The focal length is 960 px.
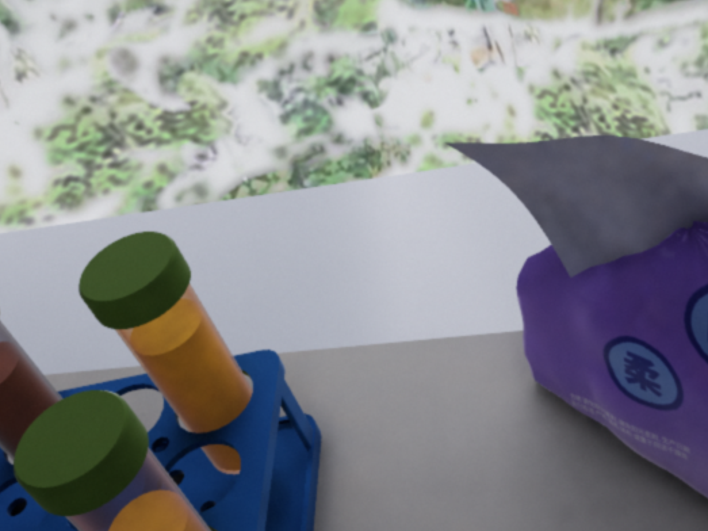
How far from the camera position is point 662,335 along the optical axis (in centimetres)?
28.8

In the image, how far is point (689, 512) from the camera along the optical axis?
0.307 meters

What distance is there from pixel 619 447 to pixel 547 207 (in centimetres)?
10.1

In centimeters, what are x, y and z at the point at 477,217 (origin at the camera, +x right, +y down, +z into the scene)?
(12.0, -4.7, 92.9)

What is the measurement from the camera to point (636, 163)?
0.852ft

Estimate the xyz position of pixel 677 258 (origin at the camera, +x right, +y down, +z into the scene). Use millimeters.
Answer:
(97, -2, 284)

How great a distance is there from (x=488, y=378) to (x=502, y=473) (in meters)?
0.046

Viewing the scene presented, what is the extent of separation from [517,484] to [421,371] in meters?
0.071

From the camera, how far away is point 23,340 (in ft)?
3.347

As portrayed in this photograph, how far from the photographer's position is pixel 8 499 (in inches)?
16.01

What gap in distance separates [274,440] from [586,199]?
0.136 m

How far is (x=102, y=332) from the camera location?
987mm

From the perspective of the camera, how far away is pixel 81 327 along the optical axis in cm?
100.5

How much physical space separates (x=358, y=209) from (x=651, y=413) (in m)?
0.708

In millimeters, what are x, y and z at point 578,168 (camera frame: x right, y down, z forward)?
(61, -26, 258)

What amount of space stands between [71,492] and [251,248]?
76.9 centimetres

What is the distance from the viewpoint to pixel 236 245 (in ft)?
3.355

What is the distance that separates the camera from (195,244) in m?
1.049
